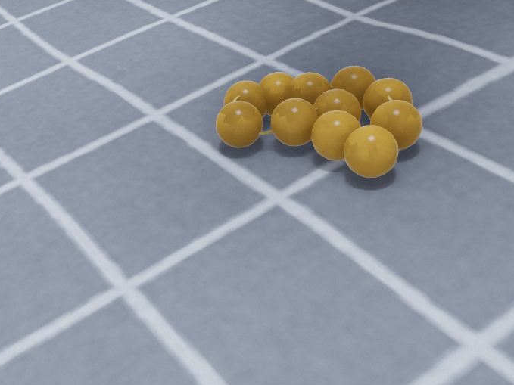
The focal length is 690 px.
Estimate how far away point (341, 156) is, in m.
0.151
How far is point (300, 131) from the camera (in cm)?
15.7
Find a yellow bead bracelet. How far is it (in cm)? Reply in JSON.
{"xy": [318, 116], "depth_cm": 15.9}
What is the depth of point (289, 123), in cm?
15.6
